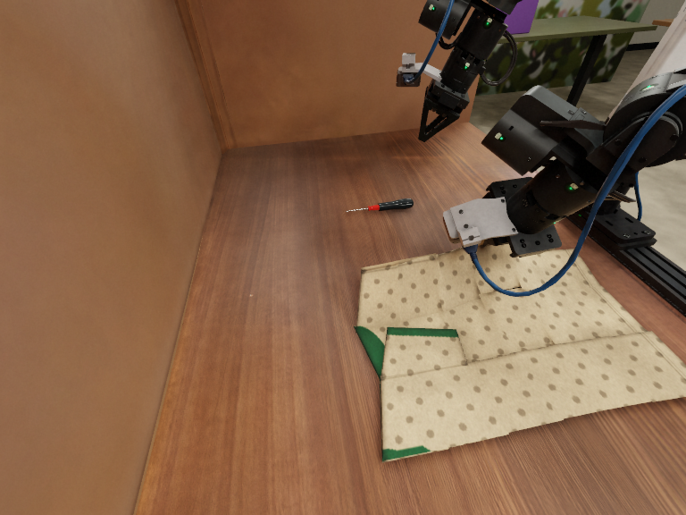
Operator: How much is the distance from the spot at 12,388 to the cream patterned cloth near 481,369?
Robot: 17.4 inches
Operator: Say which is more distant from the camera: the cream patterned cloth near 481,369 or the spot at 555,260.
Robot: the spot at 555,260
Operator: What is the true 3D distance from the spot at 340,37 to the spot at 330,357?
Robot: 31.6 inches
Operator: Which is the far one, the spot at 204,68 or the spot at 48,278?
Robot: the spot at 204,68
Operator: In this picture, how far from the camera is the spot at 330,357?
Robot: 16.9 inches
Operator: Not the pixel distance, the real one: how far is the spot at 555,260 from the spot at 204,68?
Robot: 35.6 inches
Operator: How far does the camera sit from the spot at 340,173?
Robot: 32.0 inches
Operator: So how far away from us is the spot at 12,388 in this picture?
Robot: 8.2 inches
